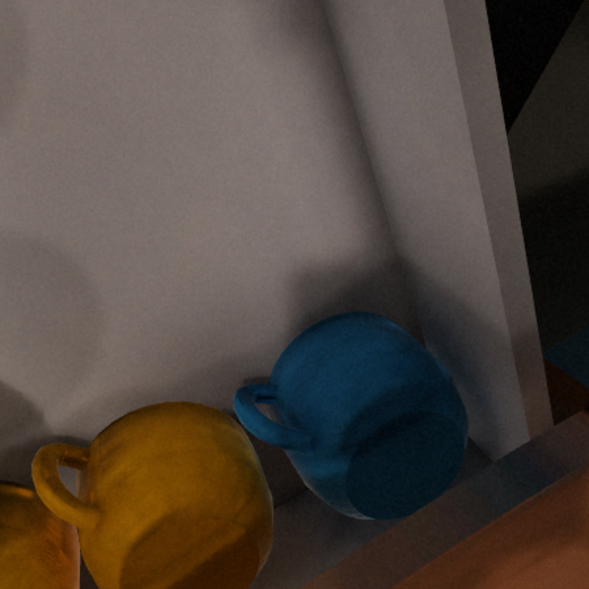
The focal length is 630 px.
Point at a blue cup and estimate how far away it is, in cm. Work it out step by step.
Location: (361, 458)
Edges: (302, 478), (429, 352)
Span in the image = √((429 - 302)² + (478 - 352)²) = 179 px
True span ≈ 8.1 cm
Distance from the camera = focal length · true span / span in the image = 630 · 8.1 / 179 = 28.5 cm
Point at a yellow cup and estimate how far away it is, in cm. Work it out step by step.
Location: (210, 501)
Edges: (79, 549), (264, 476)
Span in the image = √((264 - 79)² + (549 - 476)²) = 199 px
True span ≈ 8.2 cm
Distance from the camera = focal length · true span / span in the image = 630 · 8.2 / 199 = 26.0 cm
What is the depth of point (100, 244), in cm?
25.5
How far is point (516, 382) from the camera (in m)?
0.253
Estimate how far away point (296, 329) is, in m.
0.308
